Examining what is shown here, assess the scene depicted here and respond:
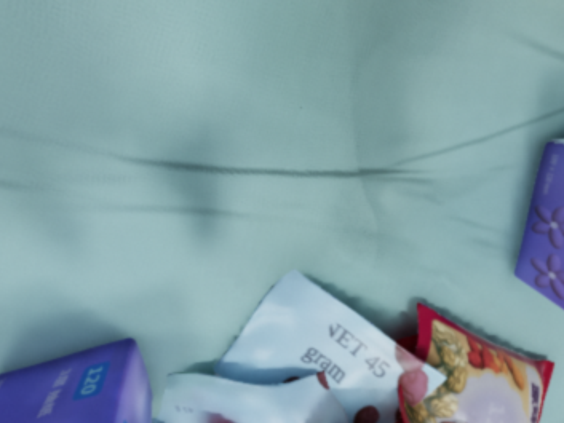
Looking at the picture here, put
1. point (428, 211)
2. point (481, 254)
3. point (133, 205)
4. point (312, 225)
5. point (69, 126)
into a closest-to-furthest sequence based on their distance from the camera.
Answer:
1. point (69, 126)
2. point (133, 205)
3. point (312, 225)
4. point (428, 211)
5. point (481, 254)

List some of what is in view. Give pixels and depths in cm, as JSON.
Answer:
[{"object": "small white snack sachet", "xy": [203, 391], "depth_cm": 24.4}]

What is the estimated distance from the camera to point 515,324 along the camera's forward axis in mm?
330

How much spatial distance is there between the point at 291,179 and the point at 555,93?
0.608ft

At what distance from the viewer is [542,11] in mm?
214

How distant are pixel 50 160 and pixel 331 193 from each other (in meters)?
0.174

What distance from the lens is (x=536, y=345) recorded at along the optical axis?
35.1 centimetres

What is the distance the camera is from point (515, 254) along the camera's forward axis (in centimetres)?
29.2

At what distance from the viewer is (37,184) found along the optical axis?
0.166 m

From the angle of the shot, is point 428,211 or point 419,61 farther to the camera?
point 428,211

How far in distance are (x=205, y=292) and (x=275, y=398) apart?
94 mm

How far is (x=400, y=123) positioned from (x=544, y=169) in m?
0.118

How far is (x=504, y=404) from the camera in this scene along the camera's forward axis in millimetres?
284

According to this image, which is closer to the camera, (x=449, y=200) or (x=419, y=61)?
(x=419, y=61)

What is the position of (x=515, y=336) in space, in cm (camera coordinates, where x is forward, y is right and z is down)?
(33.7, 21.4, 11.9)

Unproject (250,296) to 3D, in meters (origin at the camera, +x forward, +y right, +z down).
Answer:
(0.236, -0.028, 0.063)

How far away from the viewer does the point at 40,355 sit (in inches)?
8.13

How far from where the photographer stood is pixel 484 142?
0.787 feet
